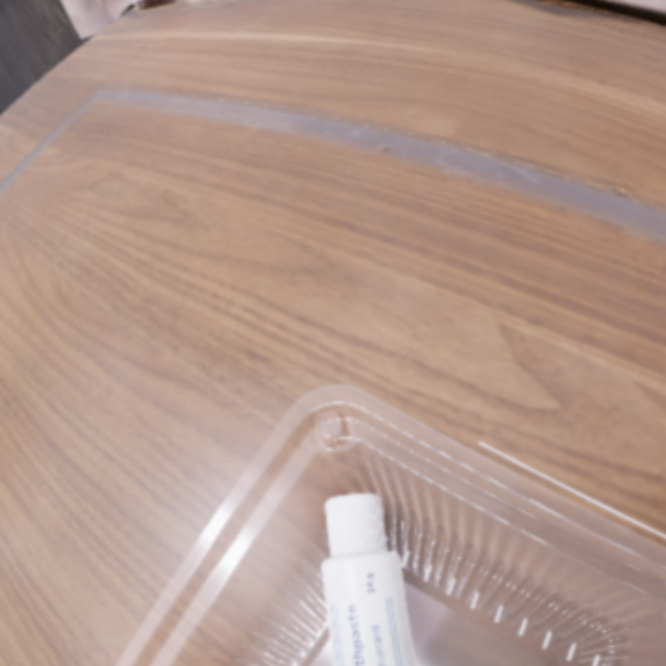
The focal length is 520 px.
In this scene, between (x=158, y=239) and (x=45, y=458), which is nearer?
(x=45, y=458)

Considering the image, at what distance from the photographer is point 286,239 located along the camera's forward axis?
24.6 cm

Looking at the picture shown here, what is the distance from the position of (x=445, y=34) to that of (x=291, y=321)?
0.808ft

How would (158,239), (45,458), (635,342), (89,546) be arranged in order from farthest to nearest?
(158,239) > (45,458) > (89,546) > (635,342)

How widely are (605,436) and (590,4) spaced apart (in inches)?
13.23

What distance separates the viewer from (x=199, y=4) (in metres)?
0.505

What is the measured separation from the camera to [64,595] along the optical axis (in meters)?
0.182

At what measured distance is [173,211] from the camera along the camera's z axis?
286 mm

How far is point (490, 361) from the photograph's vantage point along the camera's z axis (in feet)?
0.599

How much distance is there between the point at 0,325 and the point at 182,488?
0.192 m

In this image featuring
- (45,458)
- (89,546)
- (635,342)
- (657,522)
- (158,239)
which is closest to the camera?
(657,522)

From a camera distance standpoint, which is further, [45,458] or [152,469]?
[45,458]

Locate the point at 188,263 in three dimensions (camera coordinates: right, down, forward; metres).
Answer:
(-0.074, -0.035, 0.258)

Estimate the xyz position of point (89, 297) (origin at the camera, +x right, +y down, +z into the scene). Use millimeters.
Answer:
(-137, -20, 270)

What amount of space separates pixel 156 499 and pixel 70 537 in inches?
1.96

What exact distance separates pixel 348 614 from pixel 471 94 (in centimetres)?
26.9

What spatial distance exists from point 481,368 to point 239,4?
47.7cm

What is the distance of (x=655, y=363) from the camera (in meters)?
0.162

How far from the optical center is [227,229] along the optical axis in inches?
10.32

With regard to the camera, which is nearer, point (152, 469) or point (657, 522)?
point (657, 522)

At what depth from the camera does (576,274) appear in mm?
191

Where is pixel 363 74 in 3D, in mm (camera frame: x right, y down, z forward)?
(14, -169, 313)

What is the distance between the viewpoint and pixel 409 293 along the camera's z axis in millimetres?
209
